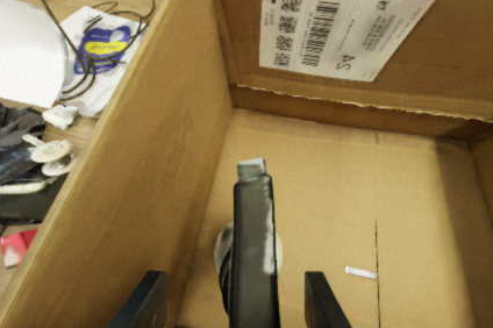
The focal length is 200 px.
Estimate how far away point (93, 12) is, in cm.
51.5
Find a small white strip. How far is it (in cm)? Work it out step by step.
Location: (370, 273)
Edges: (345, 269), (376, 276)
Span in pixels = sqrt((376 - 345)^2 + (276 - 269)^2) = 32 px
Real span: about 4.5 cm
Depth = focal length * real span / span in pixels = 200 * 4.5 / 32 = 28.1 cm
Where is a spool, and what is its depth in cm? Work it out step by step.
Location: (63, 162)
Edges: (48, 143), (63, 173)
Span in pixels = sqrt((63 - 48)^2 + (173 - 143)^2) = 34 px
Real span: about 5.7 cm
Depth = focal length * real span / span in pixels = 200 * 5.7 / 34 = 33.5 cm
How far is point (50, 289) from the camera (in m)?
0.082
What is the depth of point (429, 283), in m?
0.286
